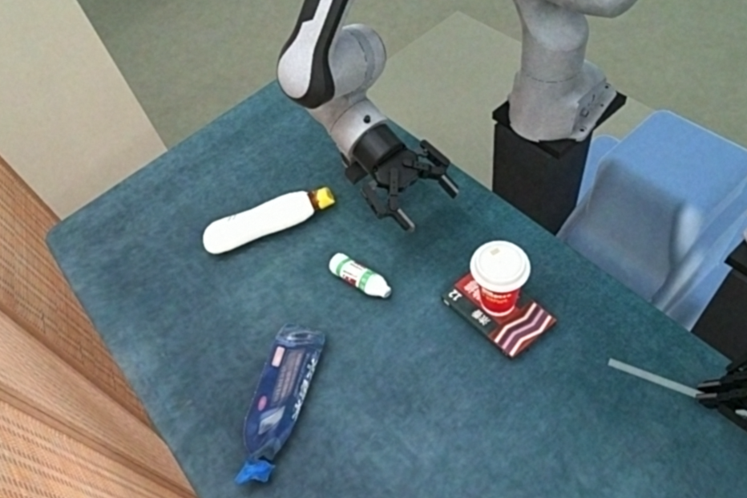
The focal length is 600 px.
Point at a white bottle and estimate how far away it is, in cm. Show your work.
Pixel: (283, 208)
Endpoints: (203, 242), (318, 198)
Span in pixels = √((318 − 203)² + (242 − 198)²) = 123 px
Real span ≈ 23.1 cm
Distance from the camera = focal length × real span / span in pixels = 600 × 23.1 / 123 = 112.7 cm
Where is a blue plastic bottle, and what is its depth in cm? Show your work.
Pixel: (299, 365)
Endpoints: (253, 465), (304, 326)
Span in pixels = √((304 − 253)² + (465 − 326)²) = 148 px
Real span ≈ 21.9 cm
Distance from the camera = focal length × real span / span in pixels = 600 × 21.9 / 148 = 88.8 cm
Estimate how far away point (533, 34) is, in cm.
101.5
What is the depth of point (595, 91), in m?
1.152
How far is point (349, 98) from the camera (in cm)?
94.1
